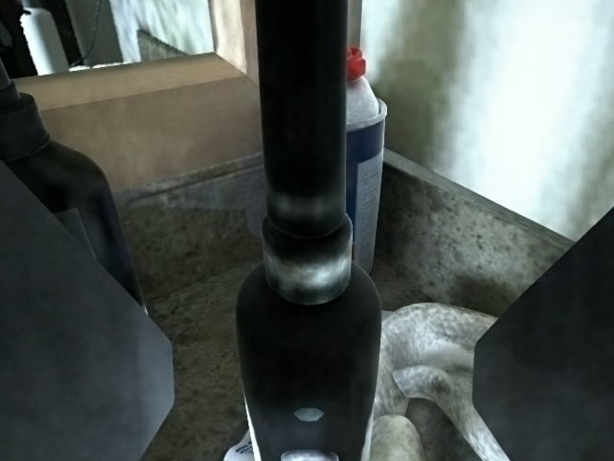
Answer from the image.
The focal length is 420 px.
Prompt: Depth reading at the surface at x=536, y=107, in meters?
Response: 0.199 m

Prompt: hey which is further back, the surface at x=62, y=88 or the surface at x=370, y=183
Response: the surface at x=370, y=183

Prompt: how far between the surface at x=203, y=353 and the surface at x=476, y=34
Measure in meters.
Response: 0.231 m

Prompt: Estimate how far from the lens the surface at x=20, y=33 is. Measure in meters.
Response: 0.191 m

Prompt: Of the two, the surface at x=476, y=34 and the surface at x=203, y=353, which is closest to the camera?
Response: the surface at x=476, y=34

